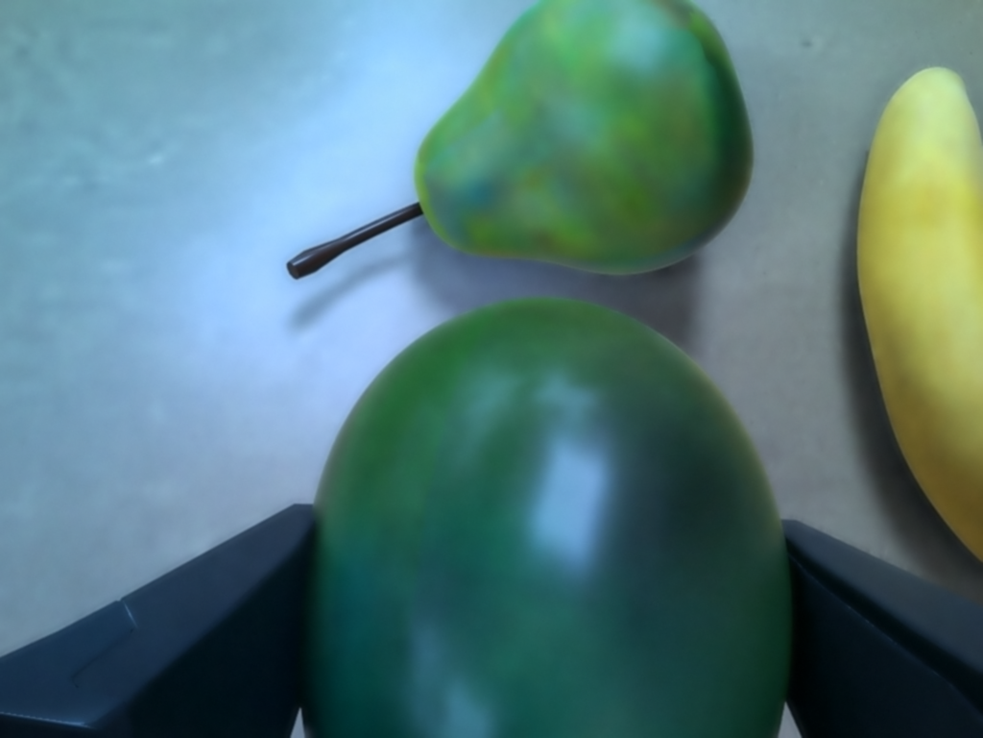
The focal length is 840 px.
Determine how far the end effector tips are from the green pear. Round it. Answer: approx. 0.10 metres
